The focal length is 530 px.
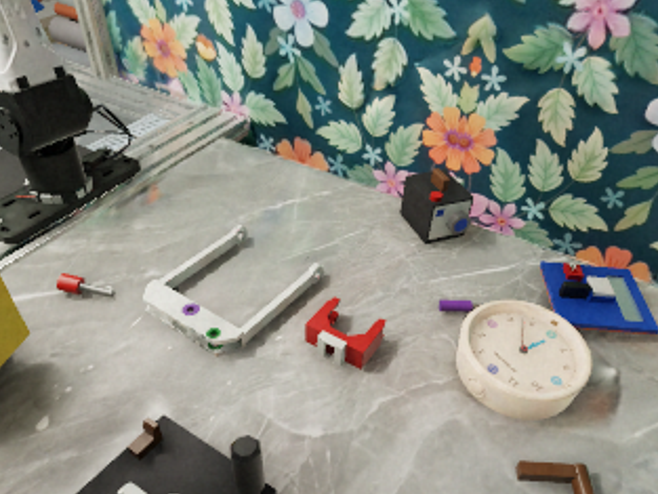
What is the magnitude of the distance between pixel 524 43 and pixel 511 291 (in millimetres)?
293

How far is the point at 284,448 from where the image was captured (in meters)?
0.44

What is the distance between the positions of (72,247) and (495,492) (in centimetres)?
52.4

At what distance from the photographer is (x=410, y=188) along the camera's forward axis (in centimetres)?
67.4

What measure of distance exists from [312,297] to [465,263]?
0.647ft

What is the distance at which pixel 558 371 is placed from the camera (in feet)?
1.57

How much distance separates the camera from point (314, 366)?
0.51m

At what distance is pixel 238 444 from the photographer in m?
0.36

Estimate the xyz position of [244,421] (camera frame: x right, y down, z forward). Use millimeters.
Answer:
(-72, 155, 461)

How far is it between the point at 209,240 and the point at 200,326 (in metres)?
0.16

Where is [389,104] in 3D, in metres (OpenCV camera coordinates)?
(0.090, -0.197, 0.771)

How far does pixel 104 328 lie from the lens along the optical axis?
542 mm

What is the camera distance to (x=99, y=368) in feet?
1.65

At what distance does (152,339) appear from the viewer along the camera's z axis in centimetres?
53.3
